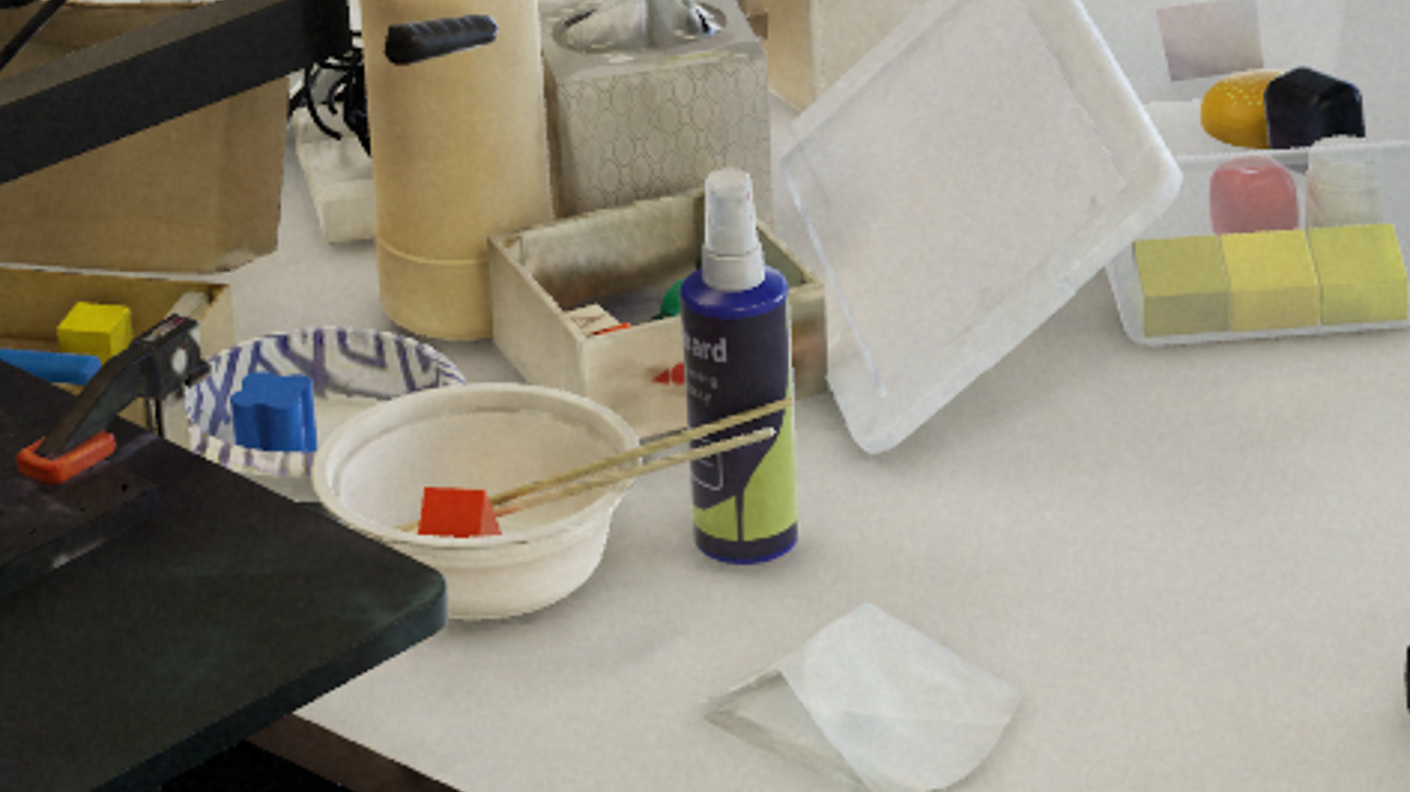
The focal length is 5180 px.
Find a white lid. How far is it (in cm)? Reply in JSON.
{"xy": [1041, 171], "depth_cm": 256.9}
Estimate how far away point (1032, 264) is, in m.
2.52
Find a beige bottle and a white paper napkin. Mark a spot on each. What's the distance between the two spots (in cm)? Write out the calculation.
Beige bottle: pixel (428, 156), depth ≈ 262.5 cm
White paper napkin: pixel (921, 733), depth ≈ 228.3 cm
Gap across the image ≈ 32.9 cm
Depth gap = 262.5 − 228.3 = 34.2 cm
Total distance = √(gap across the image² + depth gap²) = √(32.9² + 34.2²) = 47.5 cm
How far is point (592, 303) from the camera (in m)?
2.67
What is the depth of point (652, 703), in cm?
234.2
